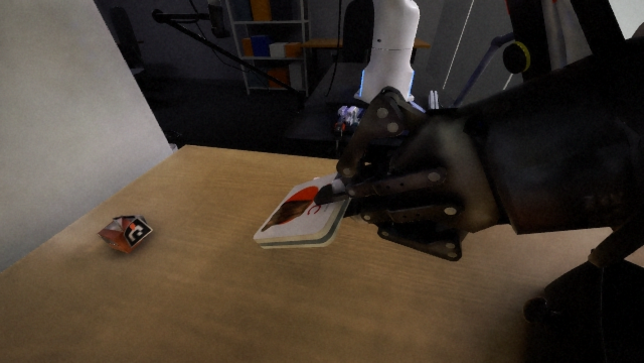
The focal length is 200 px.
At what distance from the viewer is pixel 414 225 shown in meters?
0.163

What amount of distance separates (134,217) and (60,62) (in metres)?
0.270

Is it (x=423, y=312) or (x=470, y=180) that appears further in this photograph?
(x=423, y=312)

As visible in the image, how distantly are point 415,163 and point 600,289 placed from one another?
0.580 ft

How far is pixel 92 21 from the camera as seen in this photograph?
1.089 ft

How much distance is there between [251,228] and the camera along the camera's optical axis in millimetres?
281

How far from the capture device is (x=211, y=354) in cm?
17.7

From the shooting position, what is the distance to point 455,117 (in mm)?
100

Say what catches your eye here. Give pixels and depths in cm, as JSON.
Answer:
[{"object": "small red block", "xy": [123, 228], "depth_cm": 24.6}, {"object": "alphabet booklet", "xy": [288, 220], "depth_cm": 19.4}]

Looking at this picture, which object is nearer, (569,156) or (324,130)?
(569,156)

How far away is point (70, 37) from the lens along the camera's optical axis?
312 millimetres

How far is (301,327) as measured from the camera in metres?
0.191

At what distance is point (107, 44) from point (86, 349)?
45.4 cm

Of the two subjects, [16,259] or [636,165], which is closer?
[636,165]

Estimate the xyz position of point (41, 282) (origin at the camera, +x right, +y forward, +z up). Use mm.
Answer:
(-312, 227, -113)

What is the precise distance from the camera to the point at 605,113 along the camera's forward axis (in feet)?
0.219

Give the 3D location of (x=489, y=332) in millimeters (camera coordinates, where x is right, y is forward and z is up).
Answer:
(153, 187, -138)

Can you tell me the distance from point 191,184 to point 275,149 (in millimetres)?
1688
